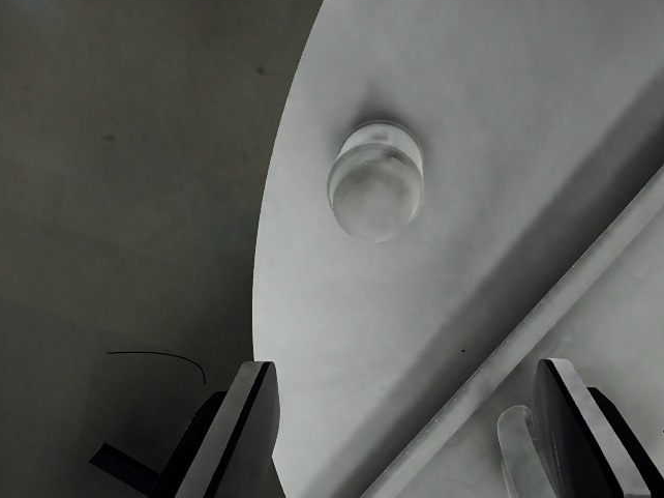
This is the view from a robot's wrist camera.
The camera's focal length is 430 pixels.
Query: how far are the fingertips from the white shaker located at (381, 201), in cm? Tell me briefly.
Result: approx 5.7 cm
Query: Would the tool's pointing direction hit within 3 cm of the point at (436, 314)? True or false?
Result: False
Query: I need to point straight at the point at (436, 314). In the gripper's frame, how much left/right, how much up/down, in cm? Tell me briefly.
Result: You'd move 2.2 cm to the right and 6.5 cm down.
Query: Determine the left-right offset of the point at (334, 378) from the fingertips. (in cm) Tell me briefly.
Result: Approximately 3.9 cm to the left.
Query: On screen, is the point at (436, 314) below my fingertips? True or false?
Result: False.
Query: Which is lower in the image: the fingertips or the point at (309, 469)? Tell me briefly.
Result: The point at (309, 469) is lower in the image.
